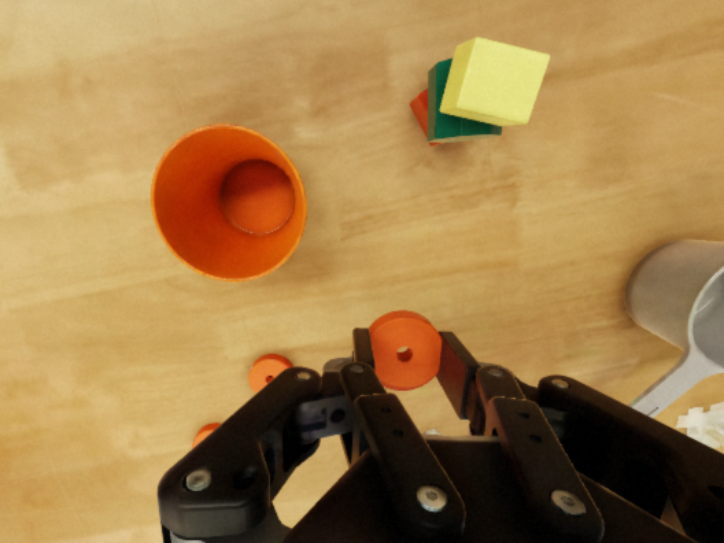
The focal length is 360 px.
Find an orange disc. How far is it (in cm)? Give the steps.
Position in the image: (413, 366)
Edge pixels: (401, 310), (414, 389)
Span in the image = √((414 − 401)² + (389 − 310)²) = 80 px
Physical span ≈ 3.8 cm
Distance from the camera = focal length × physical span / span in the image = 360 × 3.8 / 80 = 17.1 cm
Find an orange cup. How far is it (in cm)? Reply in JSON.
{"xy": [229, 224], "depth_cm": 25.5}
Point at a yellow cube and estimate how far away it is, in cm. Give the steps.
Position in the image: (491, 70)
Edge pixels: (450, 72), (537, 94)
Span in the image = √((537 − 450)² + (94 − 72)²) = 90 px
Physical span ≈ 4.1 cm
Distance from the camera = focal length × physical span / span in the image = 360 × 4.1 / 90 = 16.4 cm
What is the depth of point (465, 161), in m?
0.253
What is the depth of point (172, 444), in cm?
31.3
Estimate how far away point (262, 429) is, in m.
0.091
